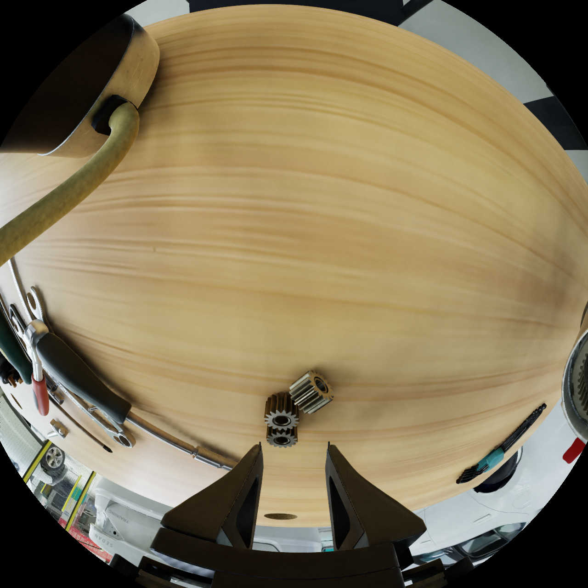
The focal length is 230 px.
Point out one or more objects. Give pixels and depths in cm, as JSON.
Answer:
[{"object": "dark handled driver", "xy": [71, 378], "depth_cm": 9.0}, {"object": "red handled ratchet wrench", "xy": [42, 330], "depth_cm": 8.9}, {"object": "small metal planet gear", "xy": [315, 387], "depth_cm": 9.6}]

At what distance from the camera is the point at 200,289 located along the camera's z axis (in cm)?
9.3

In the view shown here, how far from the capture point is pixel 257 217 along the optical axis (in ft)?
0.273

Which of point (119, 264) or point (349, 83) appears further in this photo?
point (119, 264)

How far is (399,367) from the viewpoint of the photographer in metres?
0.110

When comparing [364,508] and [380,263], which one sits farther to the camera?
[380,263]

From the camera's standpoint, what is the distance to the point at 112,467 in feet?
0.641

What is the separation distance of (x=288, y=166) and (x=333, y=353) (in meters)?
0.085

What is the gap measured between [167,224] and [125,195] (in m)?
0.029

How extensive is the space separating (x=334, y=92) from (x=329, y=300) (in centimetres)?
8.9

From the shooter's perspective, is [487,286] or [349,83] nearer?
[349,83]

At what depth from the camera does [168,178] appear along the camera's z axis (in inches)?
2.98

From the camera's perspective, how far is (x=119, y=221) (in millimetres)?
81

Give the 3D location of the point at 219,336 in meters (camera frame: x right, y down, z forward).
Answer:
(-0.035, 0.020, 0.102)

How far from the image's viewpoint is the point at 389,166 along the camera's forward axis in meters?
0.075

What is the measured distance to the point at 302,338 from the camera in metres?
0.102

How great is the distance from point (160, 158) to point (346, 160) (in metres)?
0.077

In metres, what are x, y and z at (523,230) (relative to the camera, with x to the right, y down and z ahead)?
(0.137, -0.038, 0.081)
